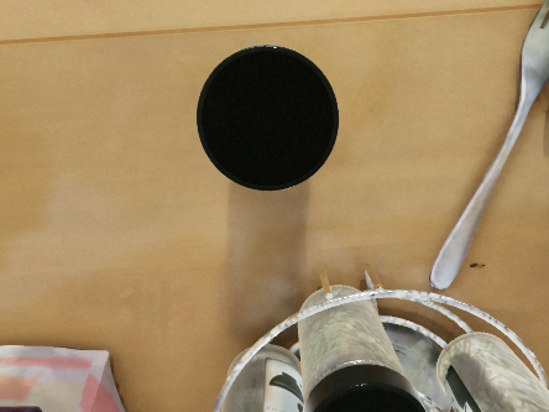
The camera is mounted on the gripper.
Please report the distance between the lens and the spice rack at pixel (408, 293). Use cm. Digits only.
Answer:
20.1
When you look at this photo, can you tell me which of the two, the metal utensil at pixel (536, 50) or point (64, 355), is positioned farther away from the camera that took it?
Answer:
point (64, 355)
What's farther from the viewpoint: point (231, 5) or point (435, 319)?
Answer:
point (435, 319)
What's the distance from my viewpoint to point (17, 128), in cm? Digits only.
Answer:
23.5
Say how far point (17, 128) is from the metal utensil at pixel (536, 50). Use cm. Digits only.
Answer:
26.2
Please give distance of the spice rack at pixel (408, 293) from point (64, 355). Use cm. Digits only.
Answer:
19.0
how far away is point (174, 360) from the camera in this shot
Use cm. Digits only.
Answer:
26.2
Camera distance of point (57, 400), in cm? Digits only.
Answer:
22.9
